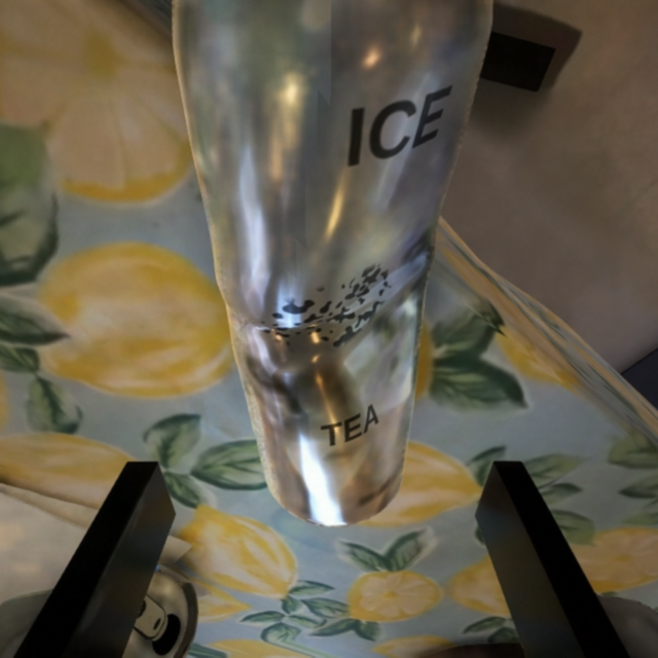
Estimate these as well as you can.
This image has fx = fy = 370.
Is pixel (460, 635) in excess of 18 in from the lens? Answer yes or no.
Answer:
No
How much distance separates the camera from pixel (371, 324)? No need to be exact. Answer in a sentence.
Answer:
Measured from the camera, pixel (371, 324) is 4 in away.
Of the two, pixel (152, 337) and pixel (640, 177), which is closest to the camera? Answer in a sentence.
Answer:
Pixel (152, 337) and pixel (640, 177) differ in depth, and the closer of them is pixel (152, 337).
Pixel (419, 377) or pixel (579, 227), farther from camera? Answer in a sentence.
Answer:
Between pixel (579, 227) and pixel (419, 377), the one that lies farther from the camera is pixel (579, 227).
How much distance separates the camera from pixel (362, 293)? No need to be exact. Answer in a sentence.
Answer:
Pixel (362, 293) has a depth from the camera of 3 in.
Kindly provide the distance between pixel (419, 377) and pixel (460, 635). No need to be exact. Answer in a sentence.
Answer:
The Euclidean distance from pixel (419, 377) to pixel (460, 635) measures 10 in.
